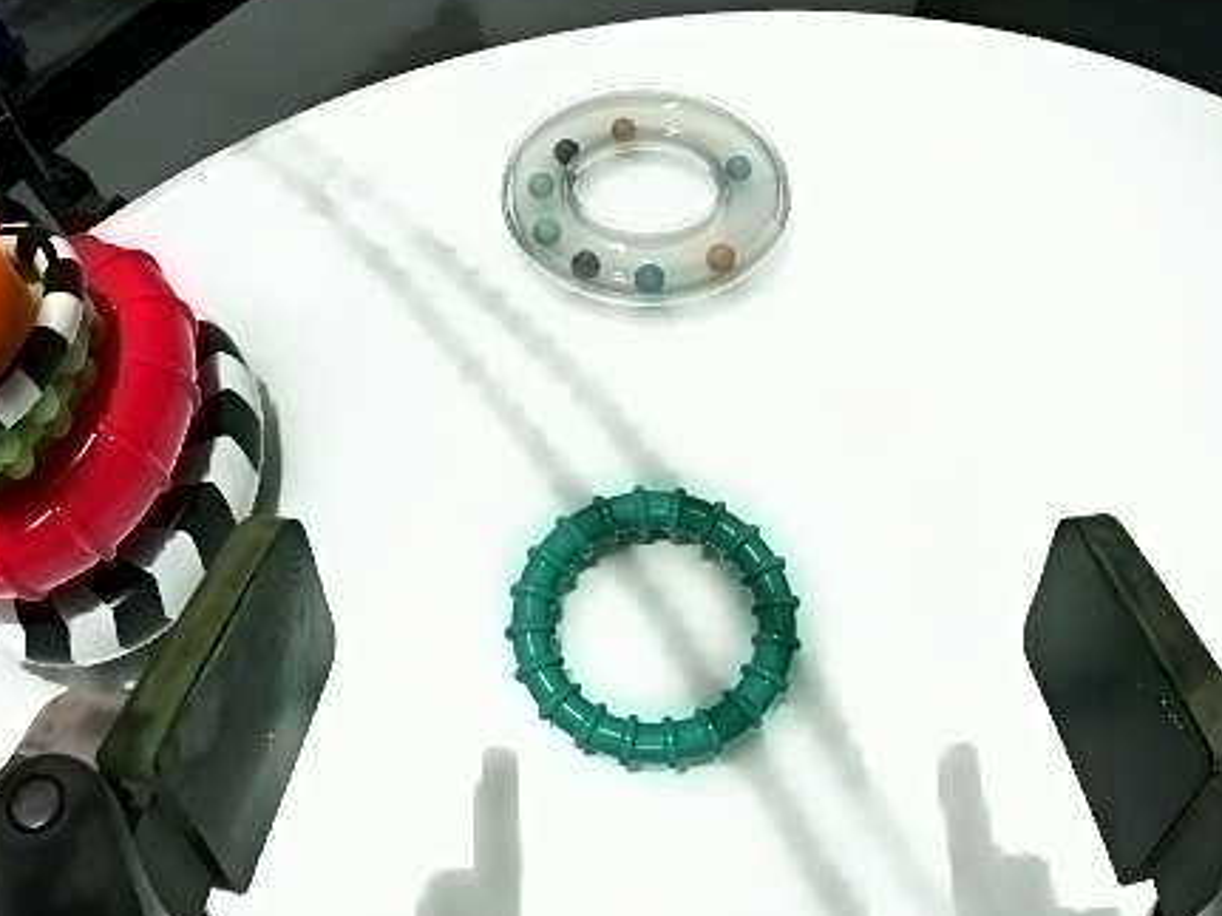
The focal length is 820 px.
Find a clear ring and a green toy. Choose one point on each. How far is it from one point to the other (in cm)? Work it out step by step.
Clear ring: pixel (537, 202), depth ≈ 21.4 cm
Green toy: pixel (775, 605), depth ≈ 16.6 cm
Gap across the image ≈ 11.0 cm
Depth gap = 21.4 - 16.6 = 4.8 cm
Distance = √(gap across the image² + depth gap²) = √(11.0² + 4.8²) = 12.0 cm
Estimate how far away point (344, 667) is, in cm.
16.5
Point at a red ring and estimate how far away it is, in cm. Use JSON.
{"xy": [86, 477], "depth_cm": 13.3}
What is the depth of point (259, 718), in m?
0.068
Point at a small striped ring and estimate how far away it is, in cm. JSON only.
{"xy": [12, 239], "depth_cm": 13.7}
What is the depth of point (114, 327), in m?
0.150
